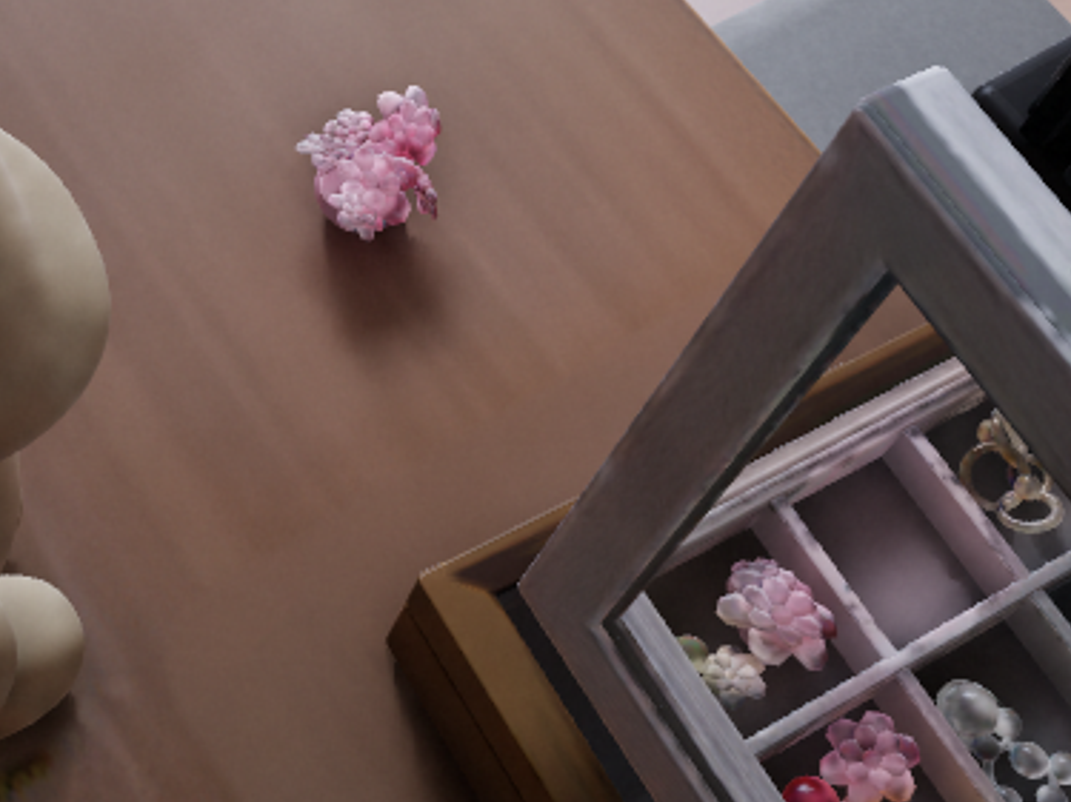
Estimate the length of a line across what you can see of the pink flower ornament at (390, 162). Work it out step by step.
Physical size ≈ 3.9 cm
Opposite edges: (314, 191), (433, 147)
Size in pixels = √((433 - 314)² + (191 - 147)²) = 127 px
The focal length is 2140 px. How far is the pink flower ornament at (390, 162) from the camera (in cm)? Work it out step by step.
Distance = focal length × physical size / size in pixels = 2140 × 3.9 / 127 = 65.7 cm
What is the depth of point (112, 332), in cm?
61.7
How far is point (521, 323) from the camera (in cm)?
63.6
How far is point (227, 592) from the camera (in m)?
0.578
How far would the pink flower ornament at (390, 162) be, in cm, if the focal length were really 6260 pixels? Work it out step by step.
Distance = focal length × physical size / size in pixels = 6260 × 3.9 / 127 = 192.2 cm
